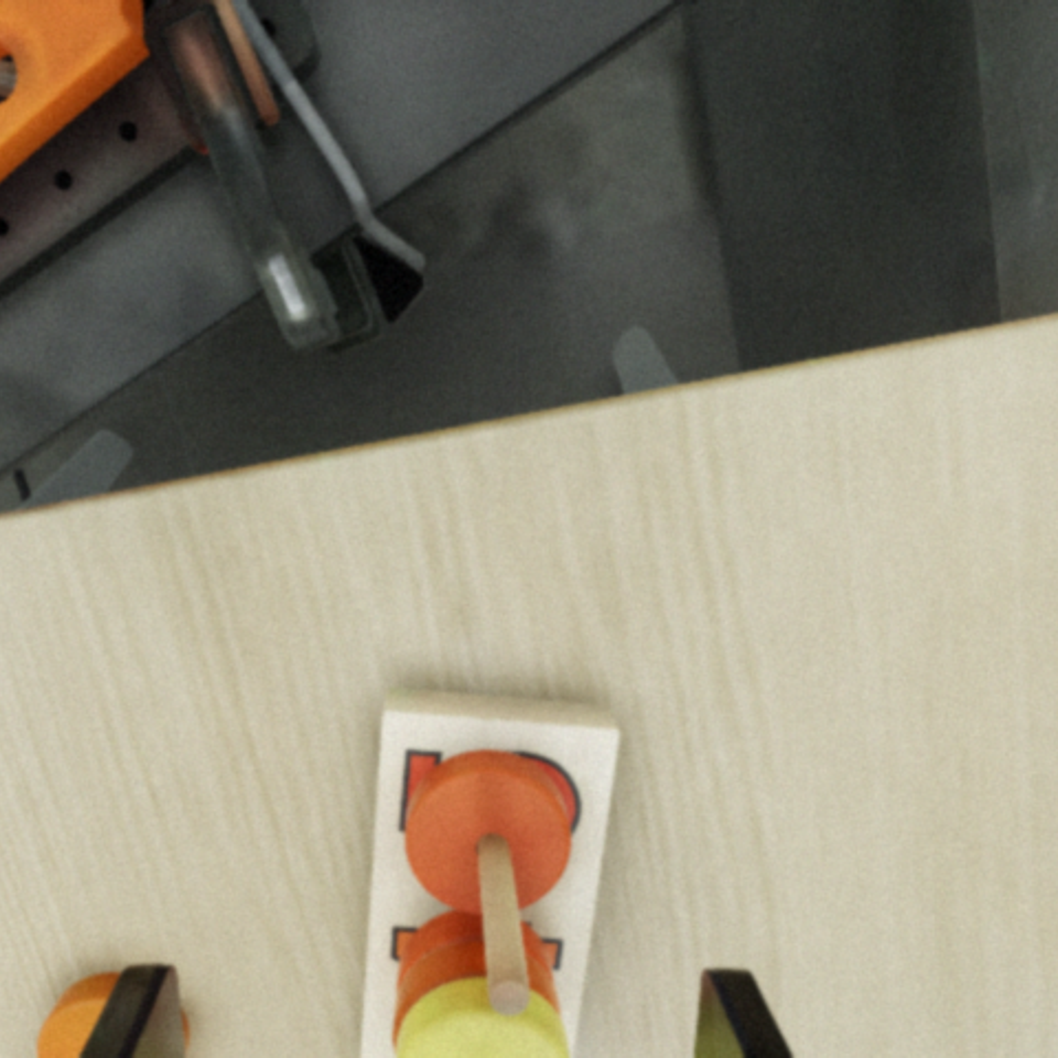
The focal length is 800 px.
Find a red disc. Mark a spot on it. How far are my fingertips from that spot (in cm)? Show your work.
Where the fingertips would meet: pixel (439, 955), depth ≈ 13.4 cm
Red disc: pixel (450, 792), depth ≈ 17.0 cm
Forward = object depth − fingertip depth = 17.0 − 13.4 = 3.6 cm
Right of the fingertips ≈ 0.2 cm
Down from the fingertips ≈ -1.6 cm
Straight-line distance = √(forward² + right² + down²) = √(3.6² + 0.2² + (-1.6)²) = 3.9 cm
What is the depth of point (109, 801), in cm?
19.8
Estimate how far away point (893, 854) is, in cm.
19.9
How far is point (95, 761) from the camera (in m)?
0.20
